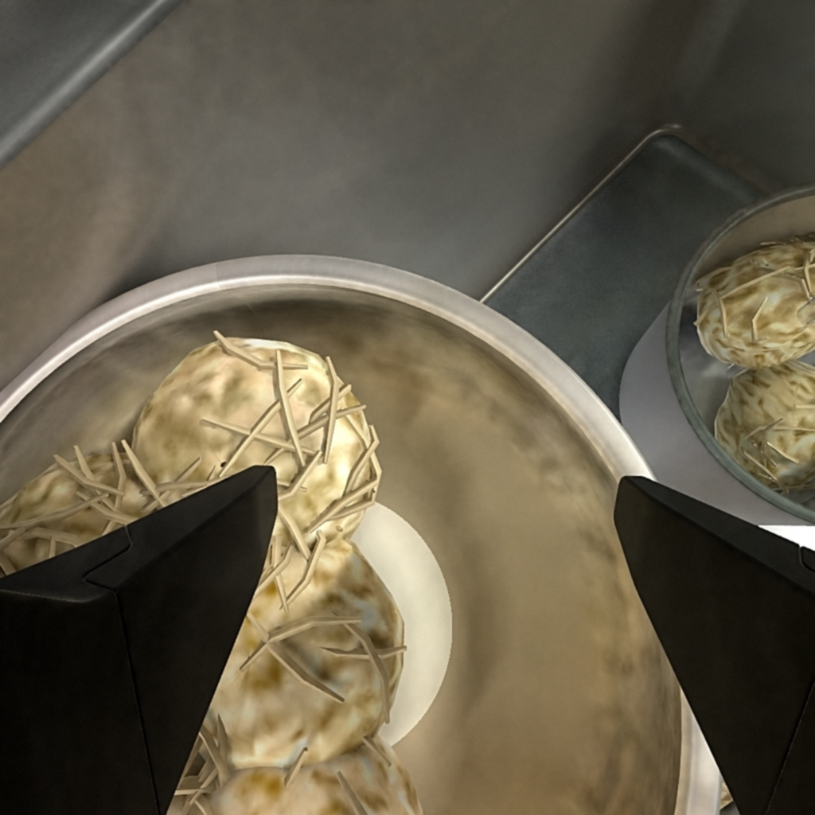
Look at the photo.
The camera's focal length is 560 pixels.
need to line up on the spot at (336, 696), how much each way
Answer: It needs 2.7 centimeters to the left and 7.0 centimeters down.
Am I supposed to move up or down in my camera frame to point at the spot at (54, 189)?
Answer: The answer is up.
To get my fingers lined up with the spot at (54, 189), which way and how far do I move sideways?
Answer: About 9.9 centimeters to the left, I think.
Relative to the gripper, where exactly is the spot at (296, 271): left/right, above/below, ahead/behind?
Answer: The fingertips need to go 4.3 centimeters to the left, 3.5 centimeters up and 7.6 centimeters forward.
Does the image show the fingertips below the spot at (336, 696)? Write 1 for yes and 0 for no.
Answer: 0.
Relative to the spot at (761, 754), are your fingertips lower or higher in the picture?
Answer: In the picture, the fingertips appear higher than the spot at (761, 754).
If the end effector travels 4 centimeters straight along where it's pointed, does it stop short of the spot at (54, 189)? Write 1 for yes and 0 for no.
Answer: 1
